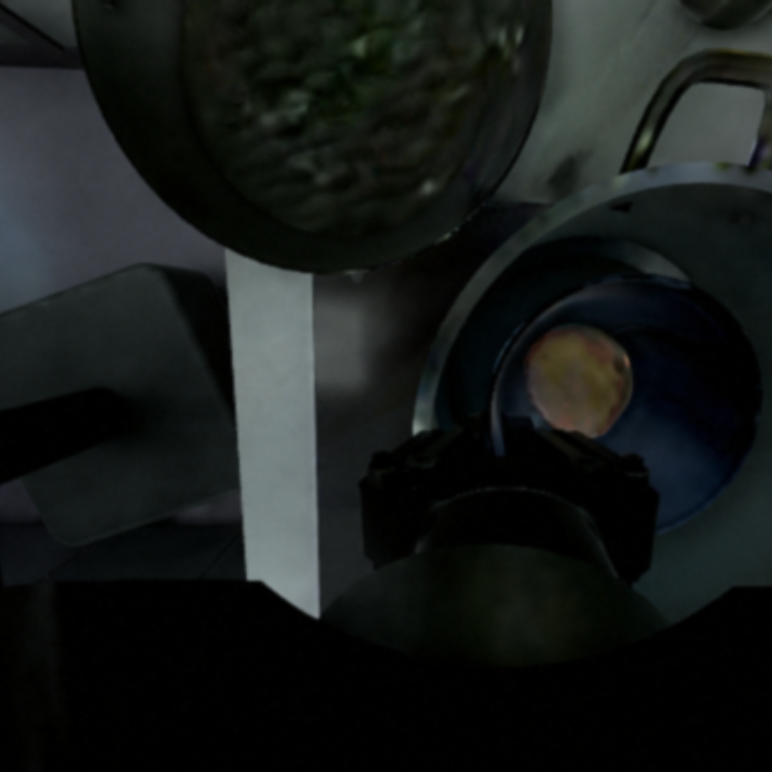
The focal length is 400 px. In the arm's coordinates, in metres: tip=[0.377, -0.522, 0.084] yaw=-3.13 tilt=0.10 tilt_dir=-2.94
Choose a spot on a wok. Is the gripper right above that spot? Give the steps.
Wok: at (122, 34)
Spot straight below the gripper: (491, 414)
Offset right in the image ≈ -0.252 m
Offset up in the image ≈ 0.264 m
Image right, in the arm's axes = (cos(yaw), sin(yaw)) = (cos(-3.13), sin(-3.13)) = (-1.000, -0.012)
Image up, in the arm's axes = (-sin(yaw), cos(yaw)) = (0.012, -1.000)
Move = offset right · image right + offset up · image up = -0.252 · (-1.000, -0.012) + 0.264 · (0.012, -1.000) = (0.255, -0.261) m
Goal = tip + move = (0.377, -0.522) + (0.255, -0.261) = (0.632, -0.783) m
Length of the move = √(0.255² + (-0.261)²) = 0.365 m
Lined up (within 0.02 m)? 0.365 ≥ 0.02, so no
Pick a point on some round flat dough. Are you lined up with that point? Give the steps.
Round flat dough: at (579, 381)
Spot straight below the gripper: (491, 414)
Offset right in the image ≈ 0.074 m
Offset up in the image ≈ 0.008 m
Image right, in the arm's axes = (cos(yaw), sin(yaw)) = (cos(-3.13), sin(-3.13)) = (-1.000, -0.012)
Image up, in the arm's axes = (-sin(yaw), cos(yaw)) = (0.012, -1.000)
Move = offset right · image right + offset up · image up = 0.074 · (-1.000, -0.012) + 0.008 · (0.012, -1.000) = (-0.074, -0.009) m
Goal = tip + move = (0.377, -0.522) + (-0.074, -0.009) = (0.303, -0.531) m
Length of the move = √((-0.074)² + (-0.009)²) = 0.075 m
Lined up (within 0.02 m)? 0.075 ≥ 0.02, so no
